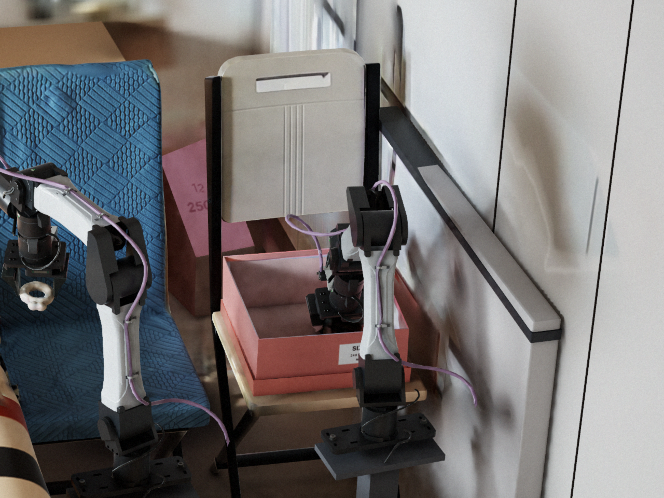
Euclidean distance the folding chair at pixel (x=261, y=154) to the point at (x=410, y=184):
0.30 m.
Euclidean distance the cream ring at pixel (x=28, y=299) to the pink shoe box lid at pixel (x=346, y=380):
0.64 m.
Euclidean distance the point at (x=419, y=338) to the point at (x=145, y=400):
0.74 m.
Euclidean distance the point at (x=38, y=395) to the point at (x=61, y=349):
0.17 m.
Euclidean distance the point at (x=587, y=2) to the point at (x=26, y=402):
1.30 m.
